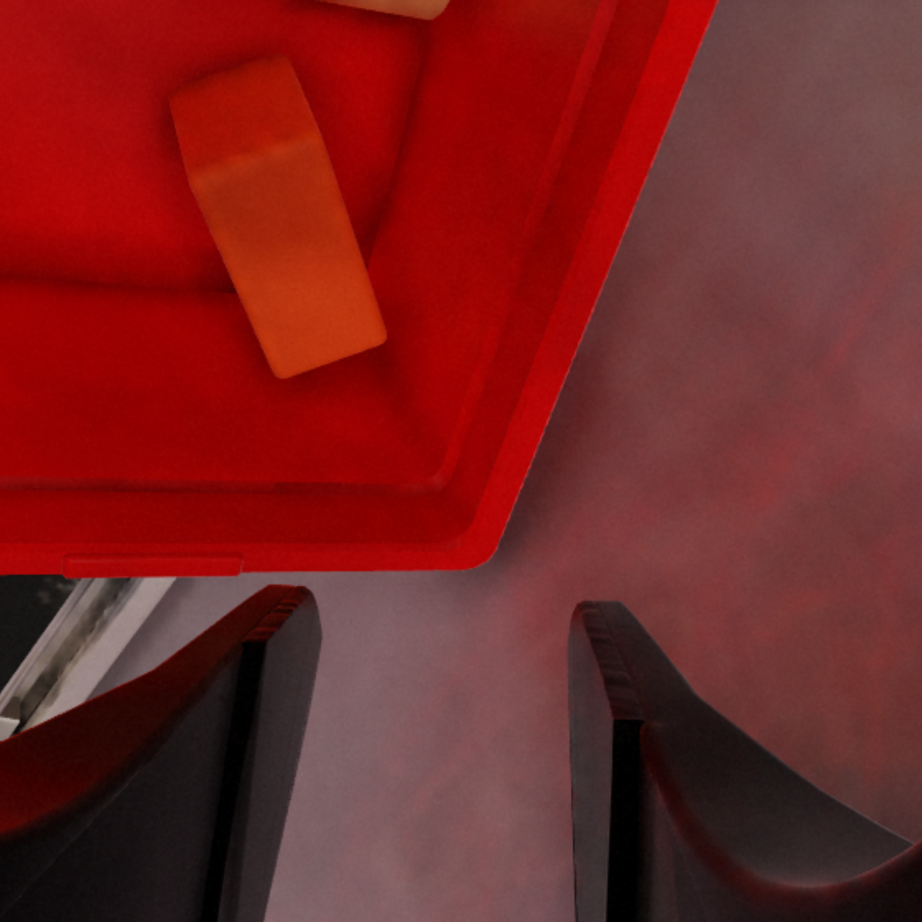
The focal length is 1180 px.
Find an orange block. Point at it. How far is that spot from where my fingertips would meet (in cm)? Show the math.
Where the fingertips would meet: pixel (444, 577), depth ≈ 14.6 cm
Orange block: pixel (303, 262), depth ≈ 19.8 cm
Forward = object depth − fingertip depth = 19.8 − 14.6 = 5.2 cm
Right of the fingertips ≈ -2.5 cm
Down from the fingertips ≈ -5.1 cm
Total distance = √(forward² + right² + down²) = √(5.2² + (-2.5)² + (-5.1)²) = 7.7 cm
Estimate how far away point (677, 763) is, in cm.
9.4
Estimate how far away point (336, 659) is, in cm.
25.1
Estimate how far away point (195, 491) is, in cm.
19.6
